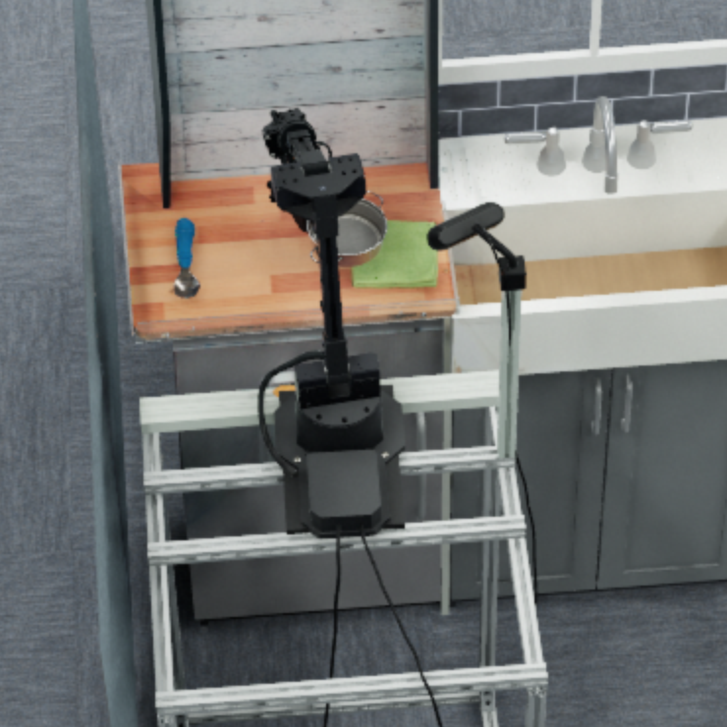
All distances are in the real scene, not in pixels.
Straight-line distance, pixel (181, 486) to pixel (111, 160): 137 centimeters.
The camera is separated from pixel (672, 580) by 445 centimeters.
The estimated depth of pixel (702, 22) from the camera is 522 centimeters.
The z-distance from the camera to pixel (722, 669) is 440 centimeters.
